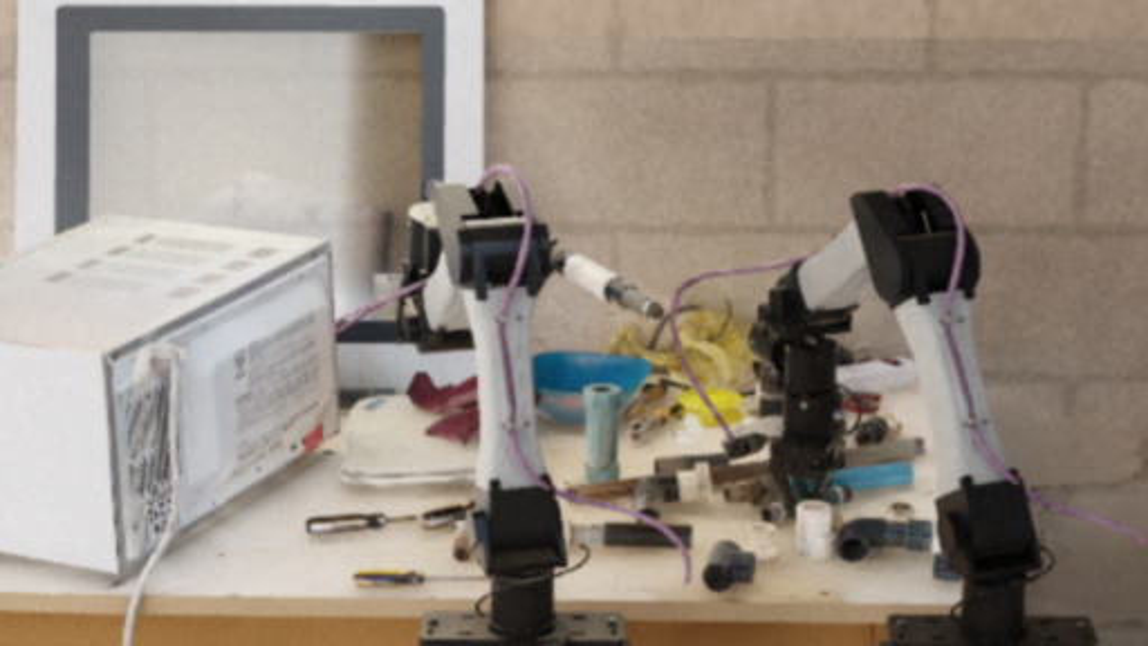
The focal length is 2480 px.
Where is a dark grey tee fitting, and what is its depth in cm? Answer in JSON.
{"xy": [725, 557], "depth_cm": 262.3}
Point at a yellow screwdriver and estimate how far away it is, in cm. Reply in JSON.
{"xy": [384, 577], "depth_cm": 262.0}
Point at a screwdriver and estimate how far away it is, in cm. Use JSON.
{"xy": [339, 523], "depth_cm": 276.4}
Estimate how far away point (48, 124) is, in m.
3.225
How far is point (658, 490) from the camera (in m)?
2.823
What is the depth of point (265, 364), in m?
2.793
